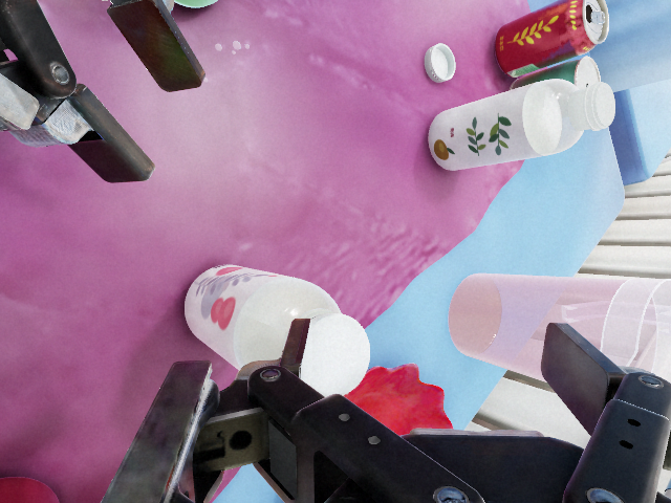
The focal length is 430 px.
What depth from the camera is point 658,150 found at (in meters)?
0.824

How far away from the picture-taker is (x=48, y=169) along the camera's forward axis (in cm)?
28.4

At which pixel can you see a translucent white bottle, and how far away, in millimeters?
[507, 117], 388 millimeters

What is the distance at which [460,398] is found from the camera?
0.523 metres

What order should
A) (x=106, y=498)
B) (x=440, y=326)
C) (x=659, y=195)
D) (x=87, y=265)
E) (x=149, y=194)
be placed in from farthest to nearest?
1. (x=659, y=195)
2. (x=440, y=326)
3. (x=149, y=194)
4. (x=87, y=265)
5. (x=106, y=498)

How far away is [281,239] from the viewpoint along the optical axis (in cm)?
37.9

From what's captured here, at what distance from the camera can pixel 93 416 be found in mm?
303

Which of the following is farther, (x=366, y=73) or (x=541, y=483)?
(x=366, y=73)

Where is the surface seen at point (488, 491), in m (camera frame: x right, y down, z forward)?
(0.028, 0.045, 0.078)

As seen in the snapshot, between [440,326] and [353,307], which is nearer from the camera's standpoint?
[353,307]

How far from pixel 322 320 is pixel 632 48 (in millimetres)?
754

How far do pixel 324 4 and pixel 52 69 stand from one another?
33.6cm

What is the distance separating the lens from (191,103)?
0.333 m

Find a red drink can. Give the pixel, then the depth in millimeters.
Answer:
(554, 38), 467 millimeters

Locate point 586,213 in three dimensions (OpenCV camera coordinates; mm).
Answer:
(409, -62, 684)

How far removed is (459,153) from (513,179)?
0.547 feet

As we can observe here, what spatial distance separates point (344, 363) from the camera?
20.3cm

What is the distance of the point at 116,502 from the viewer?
0.227 feet

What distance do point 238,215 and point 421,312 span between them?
0.240 m
